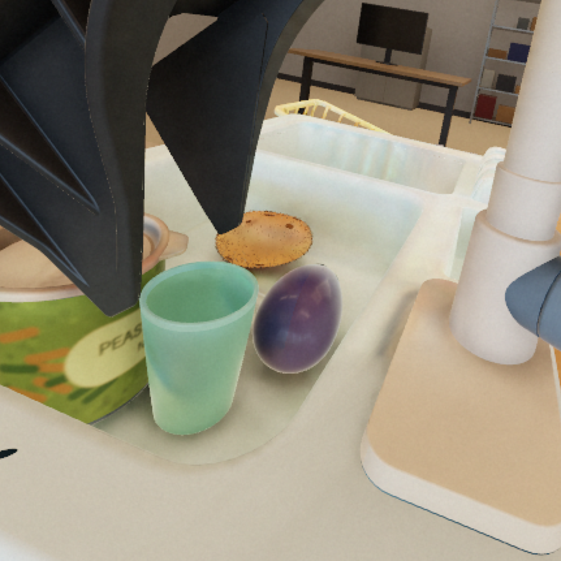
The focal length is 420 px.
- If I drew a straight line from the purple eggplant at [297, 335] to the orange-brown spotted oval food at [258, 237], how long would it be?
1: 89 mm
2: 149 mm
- 1
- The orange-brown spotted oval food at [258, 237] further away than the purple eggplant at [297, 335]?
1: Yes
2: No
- 1
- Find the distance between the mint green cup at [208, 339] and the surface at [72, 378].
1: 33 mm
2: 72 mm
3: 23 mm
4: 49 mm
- 4
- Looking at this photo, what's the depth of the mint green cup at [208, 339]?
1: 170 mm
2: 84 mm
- 1
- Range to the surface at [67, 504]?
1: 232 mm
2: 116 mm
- 2
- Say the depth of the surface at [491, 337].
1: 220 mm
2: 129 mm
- 2
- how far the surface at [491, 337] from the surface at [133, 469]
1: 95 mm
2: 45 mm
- 1
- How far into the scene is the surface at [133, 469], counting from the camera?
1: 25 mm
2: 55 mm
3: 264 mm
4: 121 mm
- 4
